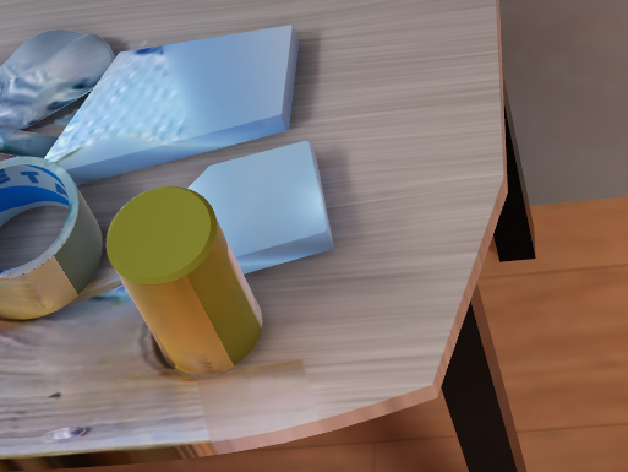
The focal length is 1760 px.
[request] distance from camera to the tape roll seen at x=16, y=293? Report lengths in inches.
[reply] 43.7 inches
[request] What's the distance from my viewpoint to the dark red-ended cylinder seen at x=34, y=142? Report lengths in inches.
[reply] 46.8 inches
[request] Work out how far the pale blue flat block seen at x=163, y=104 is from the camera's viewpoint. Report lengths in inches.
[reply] 46.5 inches
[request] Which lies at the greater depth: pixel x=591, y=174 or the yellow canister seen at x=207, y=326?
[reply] Pixel x=591, y=174
